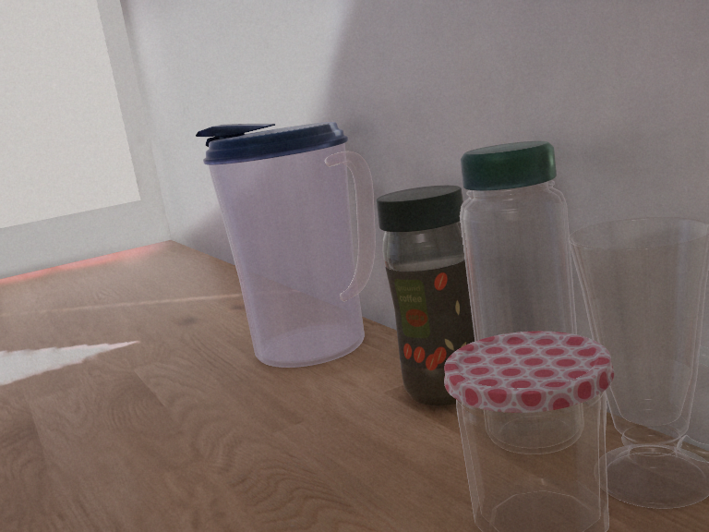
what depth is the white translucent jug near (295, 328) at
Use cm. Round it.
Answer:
67 cm
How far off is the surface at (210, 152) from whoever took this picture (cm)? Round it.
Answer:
66 cm
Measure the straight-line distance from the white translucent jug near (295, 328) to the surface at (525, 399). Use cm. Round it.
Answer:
36 cm
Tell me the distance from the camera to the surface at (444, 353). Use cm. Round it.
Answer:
54 cm
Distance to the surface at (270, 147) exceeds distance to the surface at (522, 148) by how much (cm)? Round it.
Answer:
19 cm
